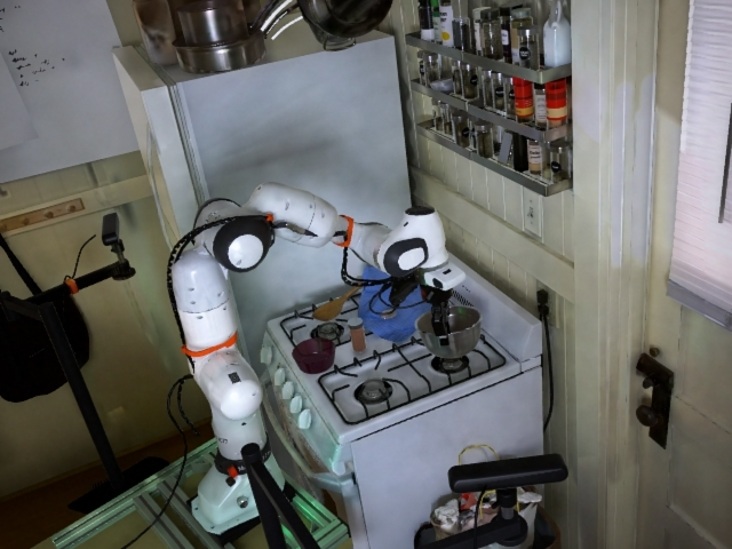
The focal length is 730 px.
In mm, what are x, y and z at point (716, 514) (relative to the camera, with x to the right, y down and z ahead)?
(837, 572, 1746)

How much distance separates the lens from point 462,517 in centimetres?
182.3

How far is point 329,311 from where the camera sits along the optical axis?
7.084ft

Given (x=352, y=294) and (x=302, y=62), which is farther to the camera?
(x=352, y=294)

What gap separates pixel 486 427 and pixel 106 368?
5.852ft

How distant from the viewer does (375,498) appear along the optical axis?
1855 millimetres

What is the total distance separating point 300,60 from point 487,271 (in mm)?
814

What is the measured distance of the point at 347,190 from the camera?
7.392ft

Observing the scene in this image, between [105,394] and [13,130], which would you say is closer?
[13,130]

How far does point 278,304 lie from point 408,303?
43.9cm

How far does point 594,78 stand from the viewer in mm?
1431

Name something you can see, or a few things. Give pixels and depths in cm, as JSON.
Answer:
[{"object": "freezer door", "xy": [150, 113], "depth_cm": 192.3}, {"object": "stove grate", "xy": [398, 348], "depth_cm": 196.5}]

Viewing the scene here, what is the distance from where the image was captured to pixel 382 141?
223.3 centimetres

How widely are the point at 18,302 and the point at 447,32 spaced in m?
1.192

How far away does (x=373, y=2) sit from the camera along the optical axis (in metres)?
1.830

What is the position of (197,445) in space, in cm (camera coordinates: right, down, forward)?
(-73.7, 74.7, 319.4)

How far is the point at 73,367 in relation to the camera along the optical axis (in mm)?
1673

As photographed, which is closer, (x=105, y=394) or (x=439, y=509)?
(x=439, y=509)
